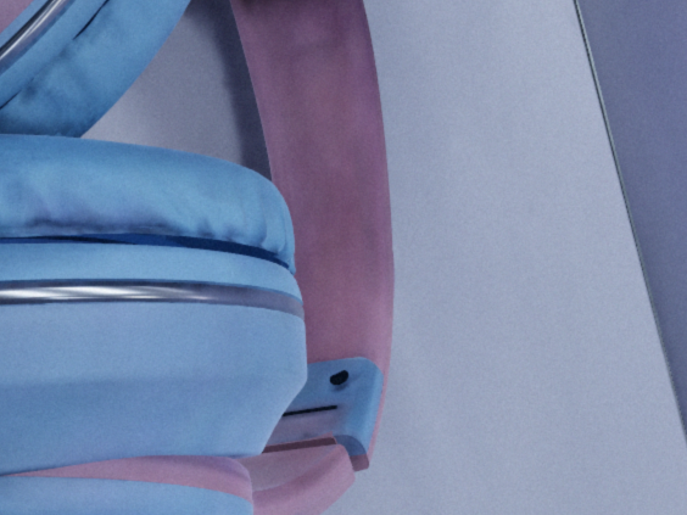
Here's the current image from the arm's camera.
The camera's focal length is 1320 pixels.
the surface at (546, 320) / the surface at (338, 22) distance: 0.183 metres
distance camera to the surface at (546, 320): 0.438 metres
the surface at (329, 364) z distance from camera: 0.260 metres
